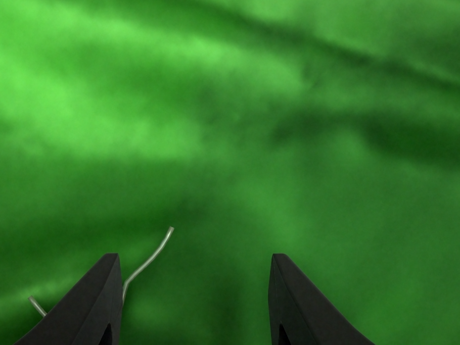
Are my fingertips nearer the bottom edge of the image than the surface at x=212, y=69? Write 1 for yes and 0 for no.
1

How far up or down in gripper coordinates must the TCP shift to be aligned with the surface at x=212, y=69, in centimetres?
up 3.0 centimetres

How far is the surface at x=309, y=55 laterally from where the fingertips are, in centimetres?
right 3.3 centimetres

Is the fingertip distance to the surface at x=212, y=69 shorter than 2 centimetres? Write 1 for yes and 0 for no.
0

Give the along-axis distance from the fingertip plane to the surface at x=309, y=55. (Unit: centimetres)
5.2 centimetres

